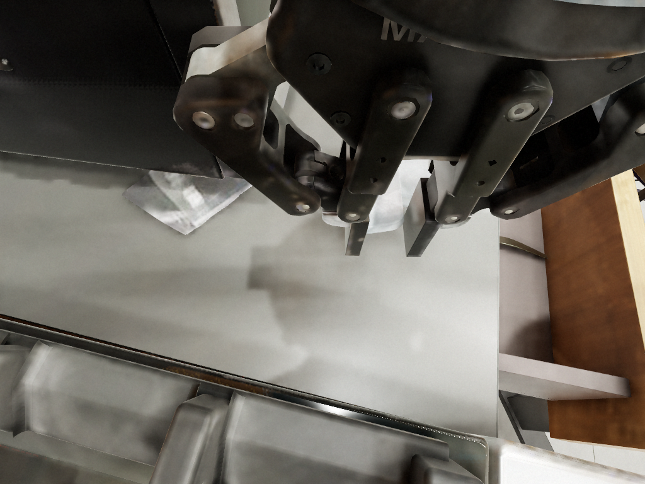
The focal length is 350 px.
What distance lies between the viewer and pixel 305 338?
189mm

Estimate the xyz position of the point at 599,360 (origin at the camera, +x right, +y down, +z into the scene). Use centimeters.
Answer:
(21.1, 9.0, 26.3)

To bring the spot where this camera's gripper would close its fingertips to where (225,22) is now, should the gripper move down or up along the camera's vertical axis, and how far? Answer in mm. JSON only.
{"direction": "up", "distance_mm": 73}

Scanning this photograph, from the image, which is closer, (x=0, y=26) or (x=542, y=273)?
(x=0, y=26)

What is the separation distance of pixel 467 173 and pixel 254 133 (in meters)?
0.057

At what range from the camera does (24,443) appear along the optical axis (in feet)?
0.434

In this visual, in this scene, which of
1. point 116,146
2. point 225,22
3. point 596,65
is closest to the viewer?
point 596,65

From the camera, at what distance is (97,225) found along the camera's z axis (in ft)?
0.721

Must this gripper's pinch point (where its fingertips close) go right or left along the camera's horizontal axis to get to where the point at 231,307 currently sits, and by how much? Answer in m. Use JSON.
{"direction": "left", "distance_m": 0.081}

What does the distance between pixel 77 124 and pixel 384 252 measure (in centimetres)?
18.1

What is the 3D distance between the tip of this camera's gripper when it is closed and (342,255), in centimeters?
4.3

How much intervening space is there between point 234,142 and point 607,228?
0.317 m

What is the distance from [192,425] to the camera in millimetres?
79

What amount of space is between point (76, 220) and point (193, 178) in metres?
0.078

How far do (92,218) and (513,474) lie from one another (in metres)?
0.250

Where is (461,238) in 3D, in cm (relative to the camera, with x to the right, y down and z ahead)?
(8.6, -0.2, 21.5)

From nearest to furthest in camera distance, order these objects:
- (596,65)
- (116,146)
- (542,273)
(596,65), (116,146), (542,273)

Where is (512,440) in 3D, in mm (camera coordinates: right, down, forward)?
(504, 526, 919)

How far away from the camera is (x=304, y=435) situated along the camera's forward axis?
9.1cm

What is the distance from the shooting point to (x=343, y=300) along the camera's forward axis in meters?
0.198

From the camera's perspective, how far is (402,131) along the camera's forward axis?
0.079 metres

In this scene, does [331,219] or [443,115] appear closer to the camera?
[443,115]

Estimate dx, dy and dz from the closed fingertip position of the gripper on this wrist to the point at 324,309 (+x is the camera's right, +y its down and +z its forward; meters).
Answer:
(-0.028, 0.042, 0.023)

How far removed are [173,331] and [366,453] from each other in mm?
138

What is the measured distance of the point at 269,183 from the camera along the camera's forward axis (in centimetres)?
10.7

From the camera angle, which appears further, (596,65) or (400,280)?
(400,280)

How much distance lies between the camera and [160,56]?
13.4 cm
